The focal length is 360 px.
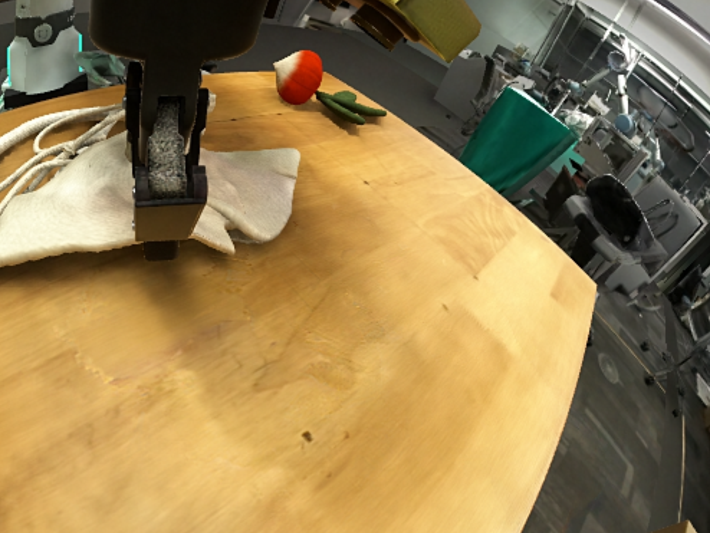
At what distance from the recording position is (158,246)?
0.611 feet

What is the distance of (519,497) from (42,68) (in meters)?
0.838

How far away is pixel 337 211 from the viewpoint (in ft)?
1.047

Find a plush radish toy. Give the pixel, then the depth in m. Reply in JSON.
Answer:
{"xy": [305, 71], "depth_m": 0.406}

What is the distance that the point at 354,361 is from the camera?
221mm

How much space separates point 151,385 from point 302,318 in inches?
4.06

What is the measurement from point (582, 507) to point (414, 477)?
5.430 ft

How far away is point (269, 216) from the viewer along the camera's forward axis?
26.9 cm

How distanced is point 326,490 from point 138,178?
165 millimetres

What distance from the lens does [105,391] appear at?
0.147 m

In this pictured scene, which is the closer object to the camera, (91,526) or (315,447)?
(91,526)

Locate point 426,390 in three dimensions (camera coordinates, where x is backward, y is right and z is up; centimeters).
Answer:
(-22.6, 4.7, -8.1)

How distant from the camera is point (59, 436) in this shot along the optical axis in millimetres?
120

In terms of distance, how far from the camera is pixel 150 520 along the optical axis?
0.381 ft

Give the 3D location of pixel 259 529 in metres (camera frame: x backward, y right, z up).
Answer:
(-0.134, -0.044, -0.123)

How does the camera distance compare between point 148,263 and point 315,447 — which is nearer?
point 315,447

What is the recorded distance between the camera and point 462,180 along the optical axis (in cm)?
48.2

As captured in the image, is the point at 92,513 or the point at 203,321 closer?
the point at 92,513
